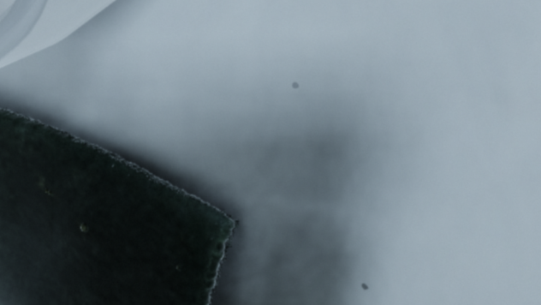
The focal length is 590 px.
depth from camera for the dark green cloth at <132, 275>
The dark green cloth at <132, 275> sits about 15.0 centimeters away.
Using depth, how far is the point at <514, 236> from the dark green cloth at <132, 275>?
It comes to 9.2 centimeters.
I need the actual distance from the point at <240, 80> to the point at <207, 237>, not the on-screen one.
I'd say 3.7 centimeters.
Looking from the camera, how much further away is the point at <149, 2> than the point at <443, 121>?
Close to 3.0 centimeters.
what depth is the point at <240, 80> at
It's about 12.6 centimeters away.
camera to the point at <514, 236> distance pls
Approximately 10.4 centimeters.
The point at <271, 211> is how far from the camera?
Approximately 13.3 centimeters.
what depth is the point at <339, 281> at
It's roughly 12.8 centimeters from the lens.
